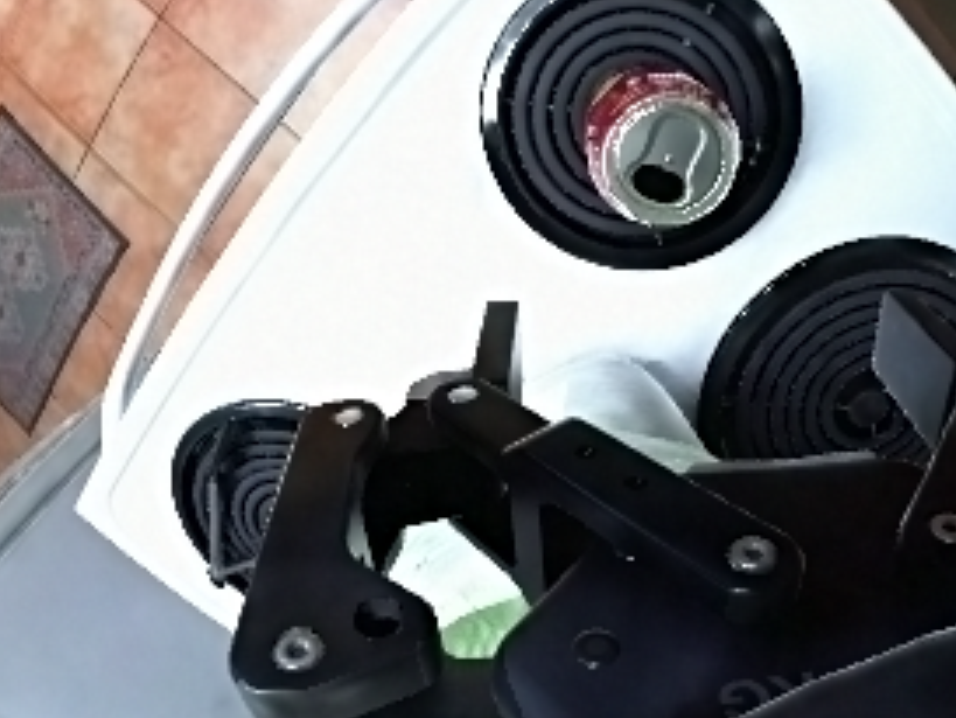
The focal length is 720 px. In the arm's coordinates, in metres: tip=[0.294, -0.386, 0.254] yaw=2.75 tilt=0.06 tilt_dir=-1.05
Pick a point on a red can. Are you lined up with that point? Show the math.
Red can: at (688, 148)
Spot straight below the gripper: (639, 143)
Offset right in the picture: about 0.014 m
Offset up in the picture: about 0.016 m
Picture right, in the arm's axes = (cos(yaw), sin(yaw)) = (cos(2.75), sin(2.75)) = (-0.924, 0.382)
Picture up, in the arm's axes = (-sin(yaw), cos(yaw)) = (-0.382, -0.924)
Move = offset right * picture right + offset up * picture up = 0.014 * (-0.924, 0.382) + 0.016 * (-0.382, -0.924) = (-0.019, -0.009) m
New position = tip + move = (0.294, -0.386) + (-0.019, -0.009) = (0.275, -0.395) m
Length of the move = sqrt((-0.019)^2 + (-0.009)^2) = 0.021 m
Lined up (within 0.02 m)? 0.021 >= 0.02, so no
